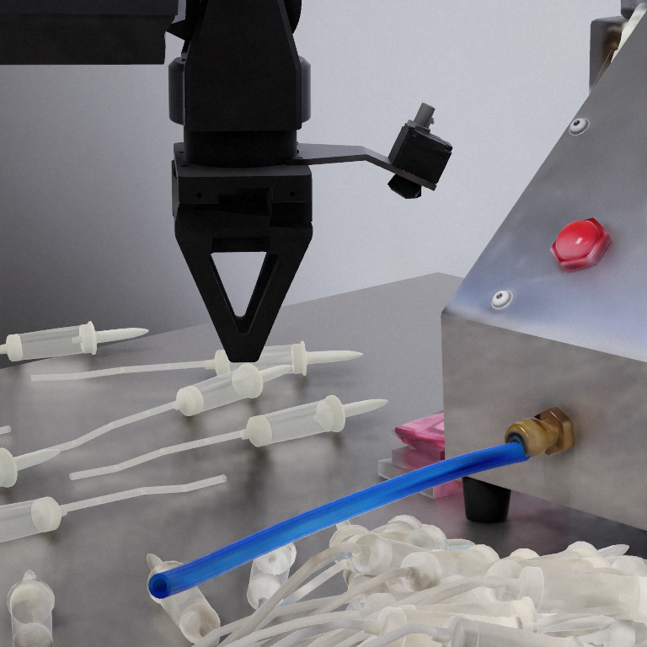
what is distance of the blue air hose at pixel x=348, y=506 to the camera
I need it in mm. Just the number. 892
The surface at x=575, y=124 — depth (mm)? Just the number. 1051
Which one is less deep in the scene, the surface at x=444, y=580 or the surface at x=581, y=516? surface at x=444, y=580
From the camera, how far is the surface at x=510, y=278 (mm)? Just the number. 1014
The surface at x=88, y=389 is how far from the camera (mm)? Just the number. 1248
Where along the depth axis is the surface at x=483, y=504, counting from the camera (mm)? Just the number. 1032
What's the camera depth reading for the surface at x=326, y=387 (mm)? Just the number. 1251
